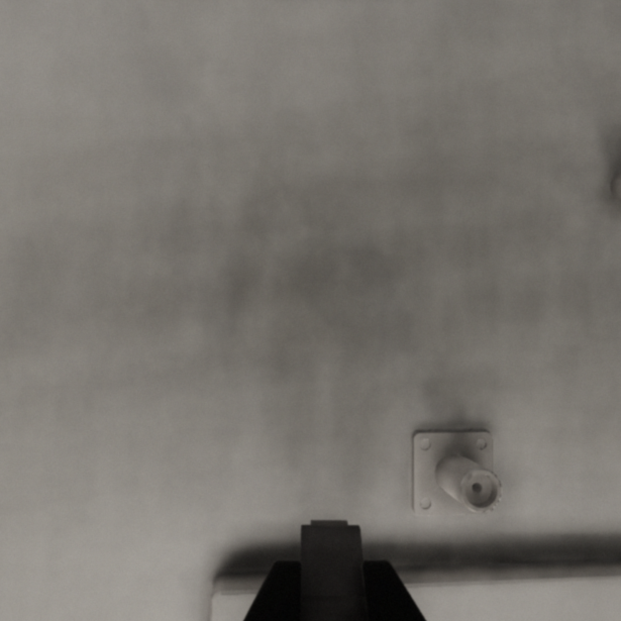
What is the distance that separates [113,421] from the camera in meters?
0.121

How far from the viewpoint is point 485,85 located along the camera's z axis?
0.438ft

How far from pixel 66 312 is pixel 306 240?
0.052 meters

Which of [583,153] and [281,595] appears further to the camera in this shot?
[583,153]

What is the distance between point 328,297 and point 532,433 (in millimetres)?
54

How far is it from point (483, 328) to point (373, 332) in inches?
0.97

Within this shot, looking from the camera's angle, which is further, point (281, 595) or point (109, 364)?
point (109, 364)

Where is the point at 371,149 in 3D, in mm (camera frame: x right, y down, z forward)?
(13, -35, 130)

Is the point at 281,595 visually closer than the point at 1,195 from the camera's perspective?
Yes

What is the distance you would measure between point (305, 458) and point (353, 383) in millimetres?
19

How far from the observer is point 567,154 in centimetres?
13.5

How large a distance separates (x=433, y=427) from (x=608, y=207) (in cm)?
6.4

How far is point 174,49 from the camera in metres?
0.127

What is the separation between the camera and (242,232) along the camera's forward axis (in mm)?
126

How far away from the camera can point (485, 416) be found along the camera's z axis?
0.424 feet

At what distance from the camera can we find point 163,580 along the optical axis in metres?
0.120

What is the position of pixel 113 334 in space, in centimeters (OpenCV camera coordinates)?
(-4.1, 0.5, 12.2)

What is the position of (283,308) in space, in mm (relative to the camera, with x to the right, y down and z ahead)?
(-6, 0, 126)

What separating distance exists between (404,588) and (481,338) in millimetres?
64

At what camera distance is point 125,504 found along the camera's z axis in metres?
0.120

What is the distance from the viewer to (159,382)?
0.402 feet
